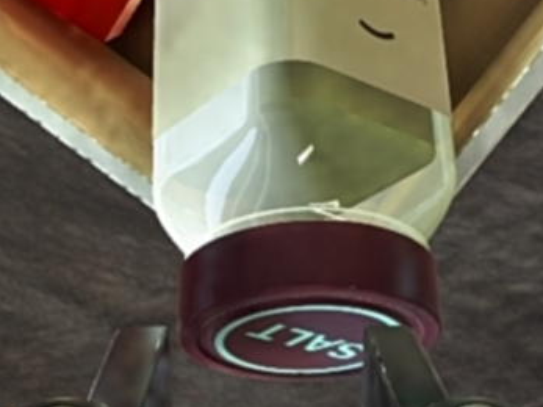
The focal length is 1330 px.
(1) From where this photo was taken, how far away is the spice jar at (285, 41) (mm)?
Solution: 216
(2) Could you figure out which of the point at (531, 271) and the point at (481, 401) is farther away?
Solution: point at (531, 271)
(3) does the point at (337, 251) sit further than 400 mm away from the lens
(yes/no)
Solution: no
